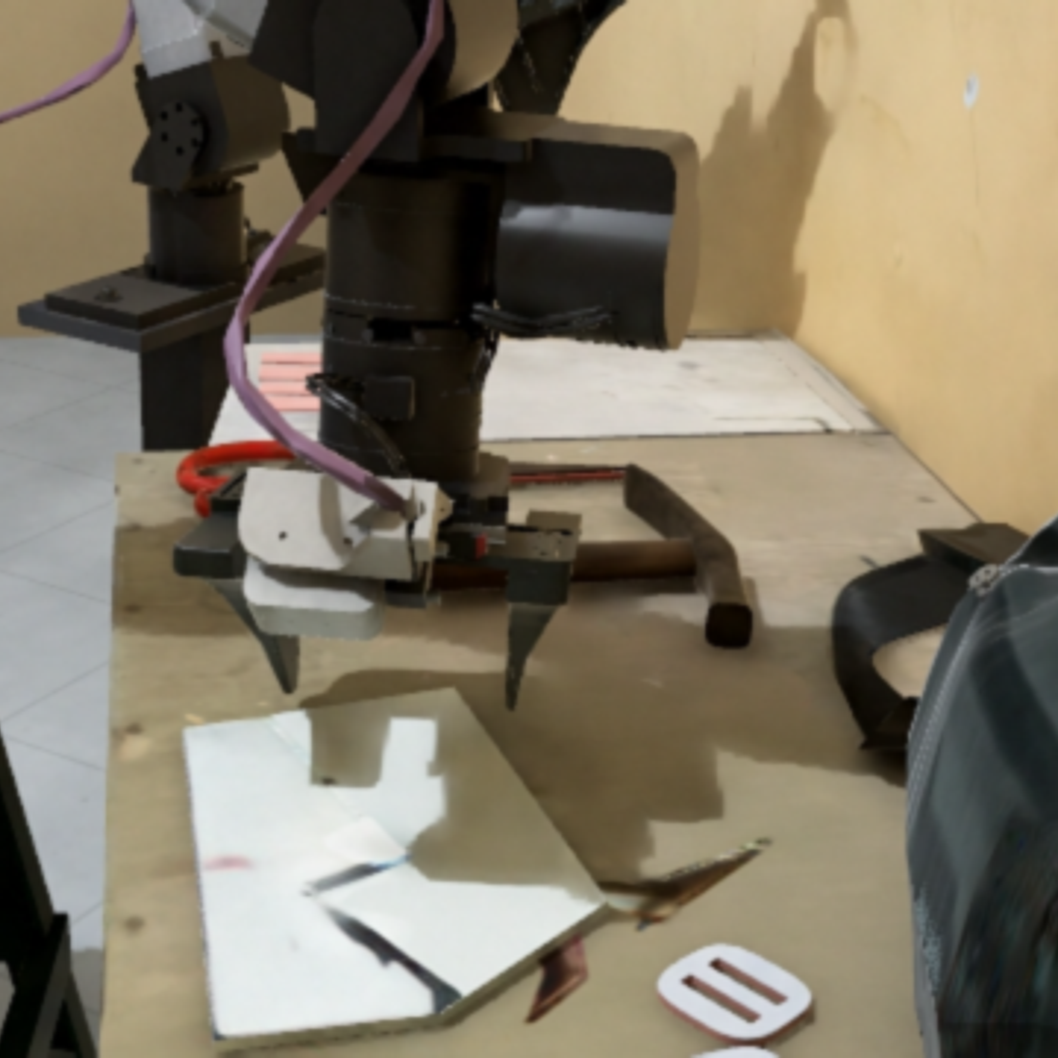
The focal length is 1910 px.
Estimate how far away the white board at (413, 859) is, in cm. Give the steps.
Physical size ≈ 12.4 cm
Edges: (197, 886), (564, 842)
Apparent size = √((564 − 197)² + (886 − 842)²) = 370 px
Distance from the camera = focal length × physical size ÷ apparent size = 1910 × 12.4 ÷ 370 = 64.0 cm
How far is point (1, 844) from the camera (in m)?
1.425
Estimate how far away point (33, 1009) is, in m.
1.339
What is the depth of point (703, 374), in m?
1.184
